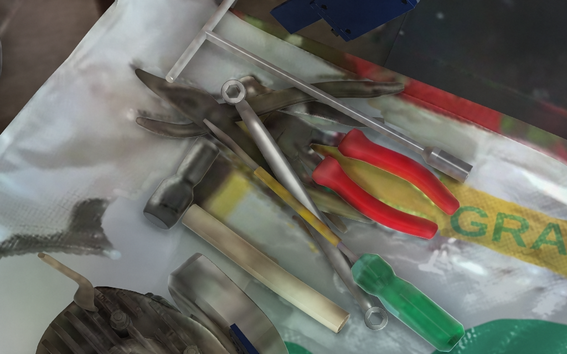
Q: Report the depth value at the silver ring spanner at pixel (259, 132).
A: Maybe 1.48 meters.
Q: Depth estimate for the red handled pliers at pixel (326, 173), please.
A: Close to 1.47 meters.
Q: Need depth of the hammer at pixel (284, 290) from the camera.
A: Depth: 1.44 meters.
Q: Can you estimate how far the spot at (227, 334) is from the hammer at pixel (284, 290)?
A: It comes to 0.12 meters.
